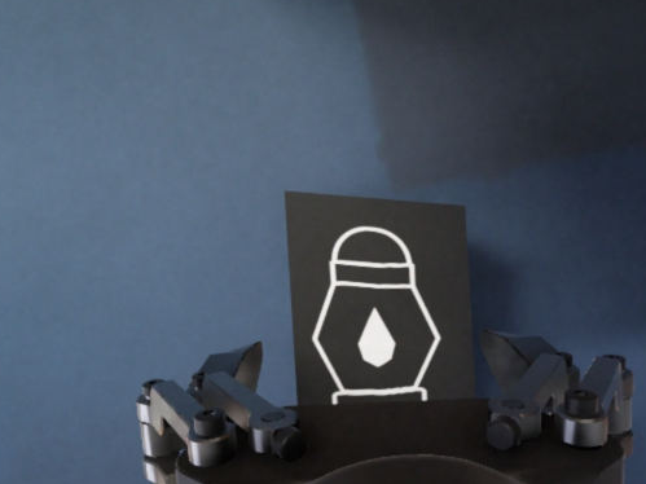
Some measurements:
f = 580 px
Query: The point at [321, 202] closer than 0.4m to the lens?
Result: yes
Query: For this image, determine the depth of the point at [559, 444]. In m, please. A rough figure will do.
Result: Maybe 0.12m.
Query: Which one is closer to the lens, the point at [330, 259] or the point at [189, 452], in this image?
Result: The closer one is the point at [189, 452].
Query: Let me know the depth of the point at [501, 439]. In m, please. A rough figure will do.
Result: About 0.12m.
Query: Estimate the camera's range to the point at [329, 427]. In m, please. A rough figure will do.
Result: Depth: 0.13m.
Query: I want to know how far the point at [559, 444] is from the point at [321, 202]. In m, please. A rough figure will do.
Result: I get 0.14m.
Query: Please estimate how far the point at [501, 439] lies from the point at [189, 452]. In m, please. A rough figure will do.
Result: Approximately 0.06m.
